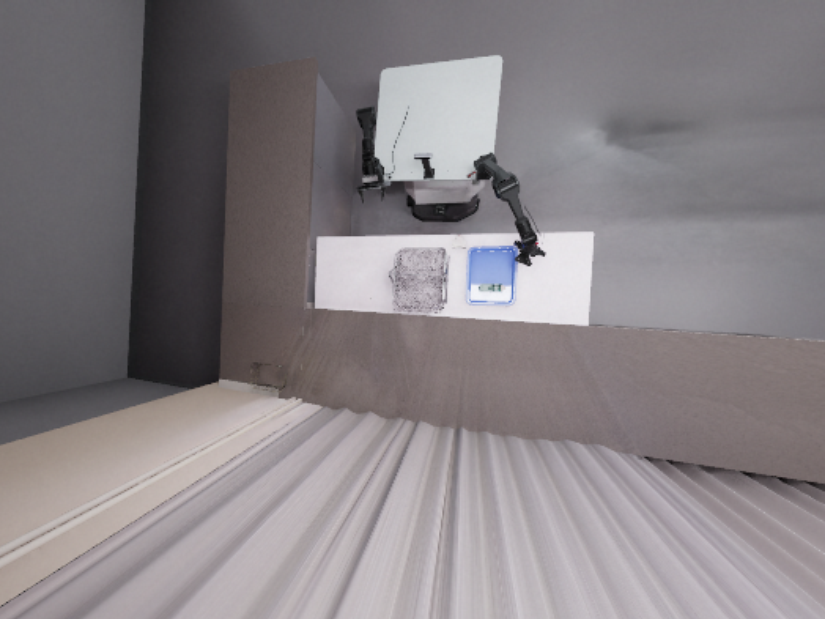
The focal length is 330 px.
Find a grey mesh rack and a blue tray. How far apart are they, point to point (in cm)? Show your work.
Grey mesh rack: pixel (394, 301), depth ≈ 181.0 cm
Blue tray: pixel (501, 260), depth ≈ 181.3 cm
Gap across the image ≈ 62.7 cm
Depth gap = 181.3 − 181.0 = 0.3 cm
Total distance = √(gap across the image² + depth gap²) = √(62.7² + 0.3²) = 62.7 cm
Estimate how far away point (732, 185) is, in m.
2.12
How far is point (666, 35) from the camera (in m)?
2.20
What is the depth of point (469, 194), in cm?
240.4
